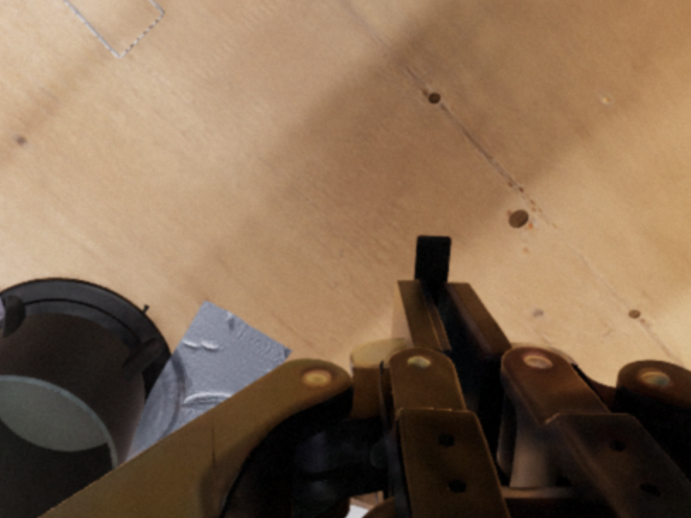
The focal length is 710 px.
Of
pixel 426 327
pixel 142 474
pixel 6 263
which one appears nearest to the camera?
pixel 142 474

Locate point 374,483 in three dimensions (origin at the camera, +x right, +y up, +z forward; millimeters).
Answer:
(5, -38, 123)

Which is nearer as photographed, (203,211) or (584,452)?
(584,452)

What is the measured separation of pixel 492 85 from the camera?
31.1 cm

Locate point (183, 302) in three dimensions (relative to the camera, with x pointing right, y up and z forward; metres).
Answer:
(-0.076, -0.020, 0.331)

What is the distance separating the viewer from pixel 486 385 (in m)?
0.136

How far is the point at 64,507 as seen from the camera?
0.086m

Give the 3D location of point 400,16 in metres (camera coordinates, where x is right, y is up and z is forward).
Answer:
(0.023, 0.102, 0.298)

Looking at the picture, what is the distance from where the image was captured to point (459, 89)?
1.019 ft

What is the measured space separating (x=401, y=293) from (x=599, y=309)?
0.737 ft

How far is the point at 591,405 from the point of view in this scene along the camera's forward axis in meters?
0.111

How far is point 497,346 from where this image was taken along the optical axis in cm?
13.8

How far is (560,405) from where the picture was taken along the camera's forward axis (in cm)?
11.2

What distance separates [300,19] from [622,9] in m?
0.137

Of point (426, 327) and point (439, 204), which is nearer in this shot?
point (426, 327)

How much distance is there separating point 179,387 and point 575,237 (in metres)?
0.201

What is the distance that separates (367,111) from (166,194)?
97 millimetres

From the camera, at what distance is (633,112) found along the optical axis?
32.1cm

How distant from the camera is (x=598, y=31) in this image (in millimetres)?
308

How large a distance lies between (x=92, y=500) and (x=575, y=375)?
78 mm

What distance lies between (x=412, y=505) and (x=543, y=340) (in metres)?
0.283

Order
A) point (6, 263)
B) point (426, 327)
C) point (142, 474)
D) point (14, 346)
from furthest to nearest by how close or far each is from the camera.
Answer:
point (6, 263) > point (14, 346) > point (426, 327) > point (142, 474)

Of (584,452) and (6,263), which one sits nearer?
(584,452)
